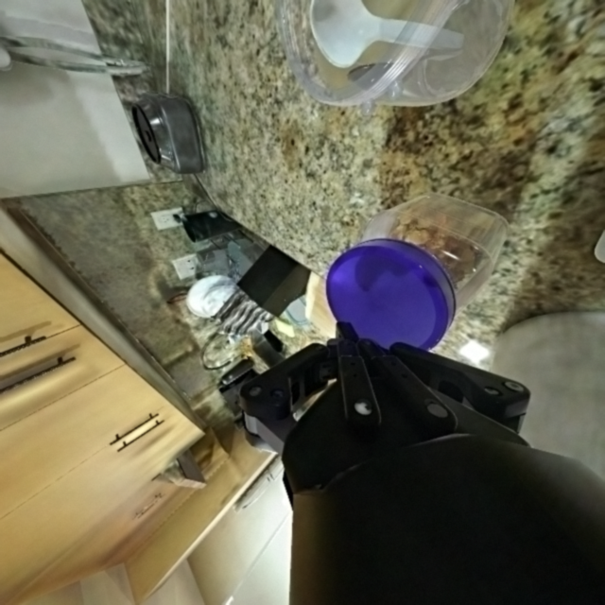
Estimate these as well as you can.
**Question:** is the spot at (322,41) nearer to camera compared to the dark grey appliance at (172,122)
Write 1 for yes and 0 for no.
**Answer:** 1

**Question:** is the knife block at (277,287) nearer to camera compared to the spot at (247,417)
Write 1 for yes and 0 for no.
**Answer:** 0

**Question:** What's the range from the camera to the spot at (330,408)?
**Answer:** 8 cm.

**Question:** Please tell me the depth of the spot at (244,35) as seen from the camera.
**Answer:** 32 cm.

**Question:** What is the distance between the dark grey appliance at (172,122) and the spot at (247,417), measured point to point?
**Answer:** 70 cm.

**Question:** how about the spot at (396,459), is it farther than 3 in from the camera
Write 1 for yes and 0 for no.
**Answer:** 0

